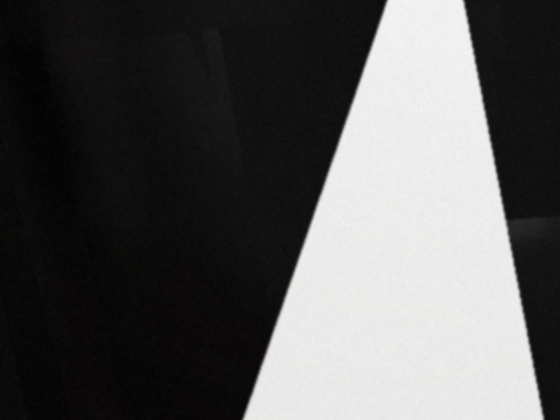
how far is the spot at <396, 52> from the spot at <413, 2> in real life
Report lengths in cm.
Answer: Roughly 10.9 centimeters in a straight line.
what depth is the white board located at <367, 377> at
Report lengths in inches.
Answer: That's 4.4 inches.
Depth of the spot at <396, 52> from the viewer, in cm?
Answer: About 29.1 centimeters.
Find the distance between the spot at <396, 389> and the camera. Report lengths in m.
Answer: Depth: 0.109 meters.
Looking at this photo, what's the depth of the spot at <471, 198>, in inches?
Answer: 6.8 inches or so.
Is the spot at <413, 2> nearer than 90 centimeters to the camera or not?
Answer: yes
